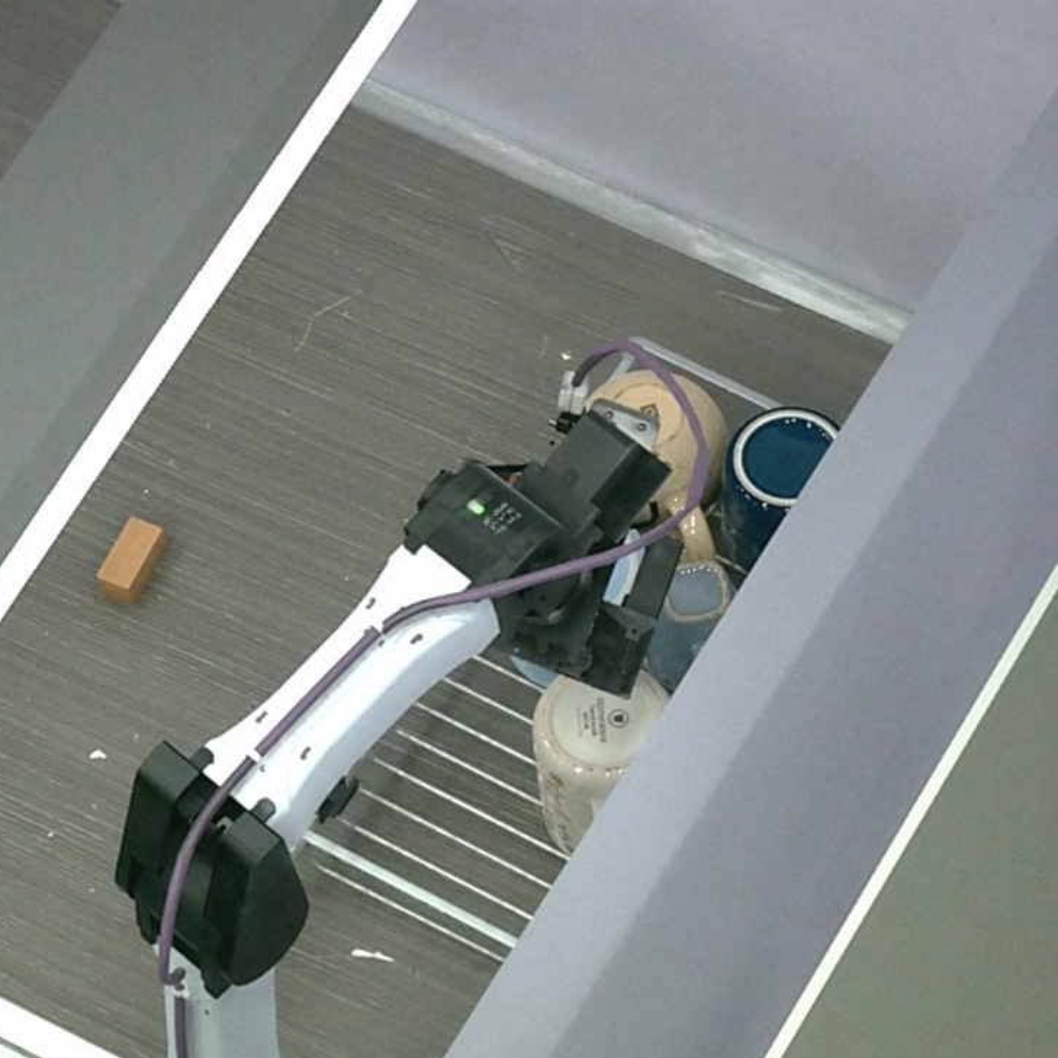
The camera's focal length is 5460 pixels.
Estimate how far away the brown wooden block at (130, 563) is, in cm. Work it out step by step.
Real size ≈ 5.5 cm
Endpoints: (111, 597), (152, 525)
Size in pixels = √((152 − 111)² + (597 − 525)²) = 83 px
Distance from the camera = focal length × real size ÷ size in pixels = 5460 × 5.5 ÷ 83 = 361.8 cm
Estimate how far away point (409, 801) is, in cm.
349.6
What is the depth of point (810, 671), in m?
2.671
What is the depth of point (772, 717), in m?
2.643
